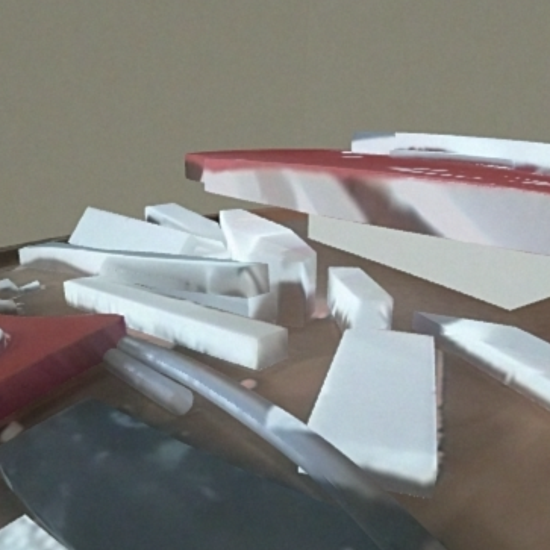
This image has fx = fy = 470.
Query: Could you estimate how far the point at (100, 521) is from the camera, in cm? Answer in a sentence.
Result: It's 8.7 cm away.
Query: What's the range from the camera to the red mushroom cap seen at (414, 185), in cm? Tell me briefly.
Result: 13.8 cm or so.
Query: Now find how far the point at (229, 281) is from the translucent plastic rod seen at (393, 523). I need it in cm. Tell me briefly.
Result: roughly 13.6 cm
Query: Can you measure the point at (100, 521) to the red mushroom cap seen at (414, 185), in cm? Tell me briefly.
Result: Around 12.5 cm.
